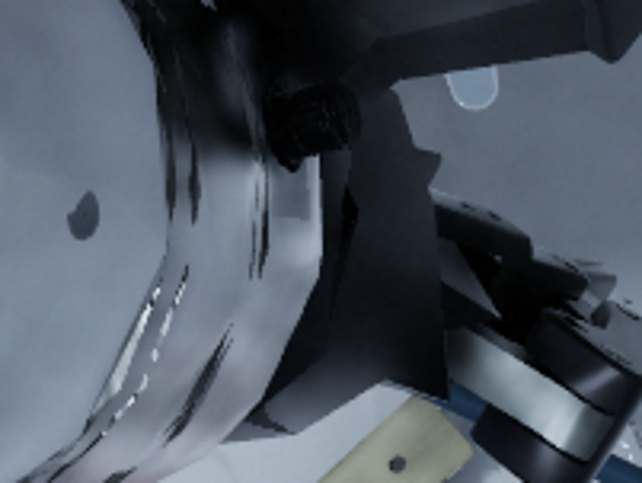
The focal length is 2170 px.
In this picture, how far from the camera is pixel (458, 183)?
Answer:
About 67.7 cm.
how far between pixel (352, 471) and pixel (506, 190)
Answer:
About 11.3 cm.
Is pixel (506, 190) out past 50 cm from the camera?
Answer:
Yes.
